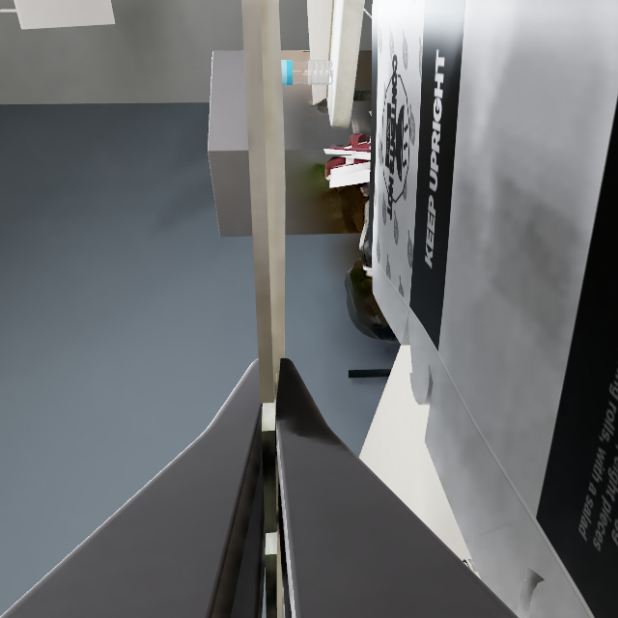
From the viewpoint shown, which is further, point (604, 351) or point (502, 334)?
point (502, 334)

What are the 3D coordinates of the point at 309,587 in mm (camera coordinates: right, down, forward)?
(0, 25, 49)

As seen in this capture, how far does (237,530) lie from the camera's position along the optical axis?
6.1 centimetres

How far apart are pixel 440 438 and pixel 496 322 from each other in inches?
3.48

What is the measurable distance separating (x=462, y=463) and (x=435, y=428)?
3.7cm

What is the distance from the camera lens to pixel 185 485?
0.066 m

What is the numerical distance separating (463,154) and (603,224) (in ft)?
0.314

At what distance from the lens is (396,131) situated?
0.310 m

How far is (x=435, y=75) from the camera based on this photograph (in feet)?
0.769

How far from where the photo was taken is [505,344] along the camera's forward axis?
18.2 centimetres

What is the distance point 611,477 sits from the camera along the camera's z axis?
12.6cm

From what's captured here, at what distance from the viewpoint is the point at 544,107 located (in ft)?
0.482

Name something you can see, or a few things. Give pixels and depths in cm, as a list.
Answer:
- clear water bottle (294, 75): 129.4 cm

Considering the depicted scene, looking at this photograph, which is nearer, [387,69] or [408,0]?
[408,0]

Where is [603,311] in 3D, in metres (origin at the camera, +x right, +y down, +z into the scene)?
(0.068, 0.001, 0.126)

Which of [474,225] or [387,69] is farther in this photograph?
[387,69]

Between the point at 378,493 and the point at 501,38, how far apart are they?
0.158 metres

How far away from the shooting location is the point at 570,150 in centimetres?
13.5
